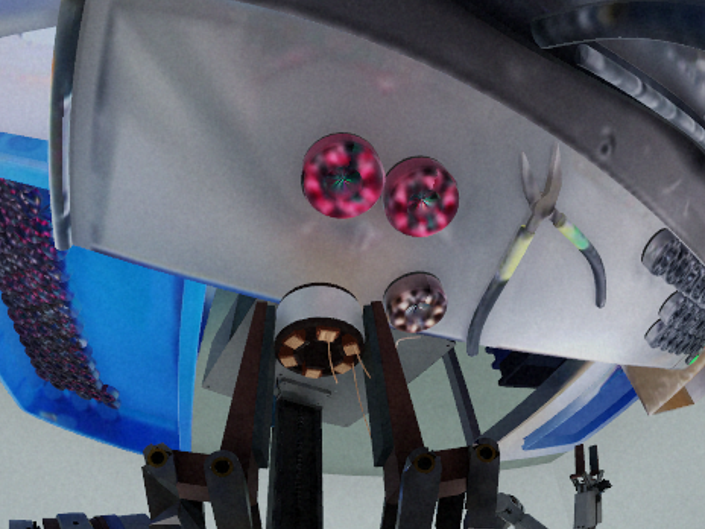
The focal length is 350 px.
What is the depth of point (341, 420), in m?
1.144
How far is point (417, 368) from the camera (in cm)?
96.1
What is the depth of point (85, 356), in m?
0.447
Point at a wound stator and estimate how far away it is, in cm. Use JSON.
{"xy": [303, 342], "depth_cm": 12.4}
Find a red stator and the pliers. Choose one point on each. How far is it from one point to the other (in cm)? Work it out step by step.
Red stator: at (433, 193), depth ≈ 15.1 cm
Pliers: at (541, 209), depth ≈ 15.8 cm
Difference across the image ≈ 6.6 cm
Depth difference = 15.8 − 15.1 = 0.7 cm
Total distance = √(difference across the image² + depth difference²) = √(6.6² + 0.7²) = 6.6 cm
